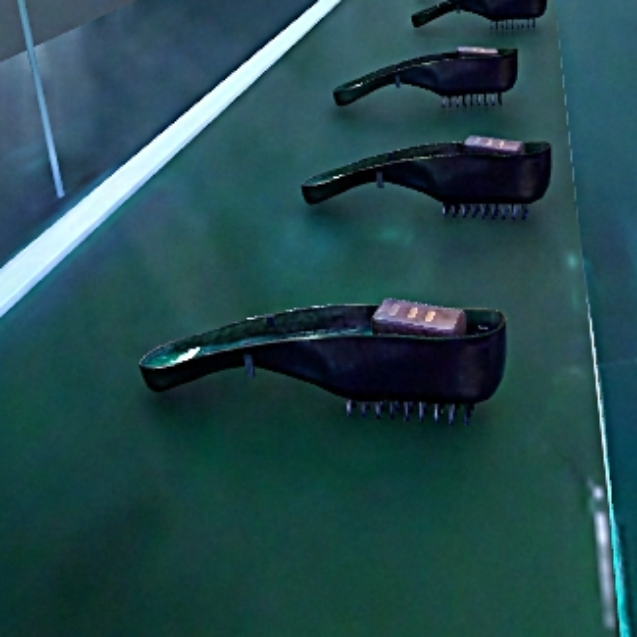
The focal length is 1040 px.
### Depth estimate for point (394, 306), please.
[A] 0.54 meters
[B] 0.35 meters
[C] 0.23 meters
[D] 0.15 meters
[A]

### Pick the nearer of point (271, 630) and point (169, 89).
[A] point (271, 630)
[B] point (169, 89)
[A]

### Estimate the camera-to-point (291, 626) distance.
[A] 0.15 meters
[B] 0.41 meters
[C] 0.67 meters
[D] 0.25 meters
[B]

